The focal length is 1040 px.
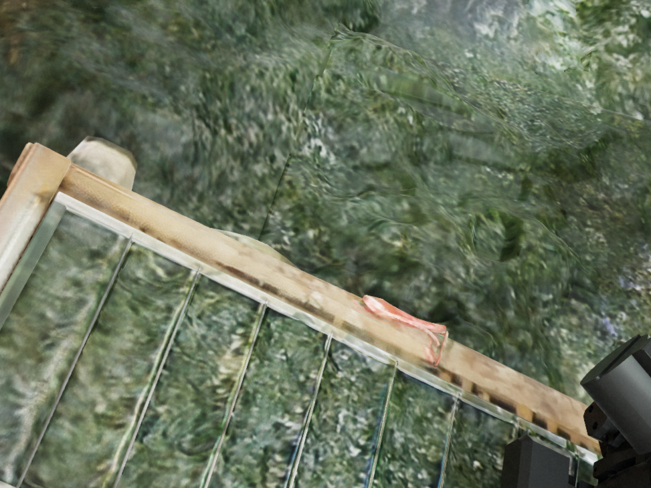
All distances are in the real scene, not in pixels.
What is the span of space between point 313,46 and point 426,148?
0.189m

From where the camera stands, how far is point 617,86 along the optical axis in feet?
4.598

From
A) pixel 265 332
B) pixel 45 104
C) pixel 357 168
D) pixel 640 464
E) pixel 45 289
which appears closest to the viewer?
pixel 640 464

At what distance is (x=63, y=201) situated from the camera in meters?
0.816

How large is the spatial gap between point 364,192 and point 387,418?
41.0cm

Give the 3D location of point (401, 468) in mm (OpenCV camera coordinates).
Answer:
(62, 182, 839)

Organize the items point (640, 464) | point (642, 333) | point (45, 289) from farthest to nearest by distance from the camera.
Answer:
point (642, 333), point (45, 289), point (640, 464)

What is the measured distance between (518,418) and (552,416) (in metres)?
0.061

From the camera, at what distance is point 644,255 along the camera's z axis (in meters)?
1.227

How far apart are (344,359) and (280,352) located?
6.0 centimetres

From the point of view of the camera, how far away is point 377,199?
3.874 feet

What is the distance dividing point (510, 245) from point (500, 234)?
0.022 m

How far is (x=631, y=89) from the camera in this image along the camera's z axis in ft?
4.592

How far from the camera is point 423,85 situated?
1.290m

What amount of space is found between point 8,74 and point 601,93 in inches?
30.38

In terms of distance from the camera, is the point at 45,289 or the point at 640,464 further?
the point at 45,289

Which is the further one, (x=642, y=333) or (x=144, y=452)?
(x=642, y=333)

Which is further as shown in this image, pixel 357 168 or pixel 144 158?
pixel 357 168

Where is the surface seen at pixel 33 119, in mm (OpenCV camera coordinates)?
(-298, -126, 1060)

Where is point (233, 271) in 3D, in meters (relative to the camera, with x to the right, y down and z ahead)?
(-0.077, 0.023, 0.877)

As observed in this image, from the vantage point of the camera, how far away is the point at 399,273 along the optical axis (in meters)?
1.098

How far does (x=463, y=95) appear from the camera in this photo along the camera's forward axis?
1352 millimetres

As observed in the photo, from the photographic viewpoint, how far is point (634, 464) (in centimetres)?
74.7
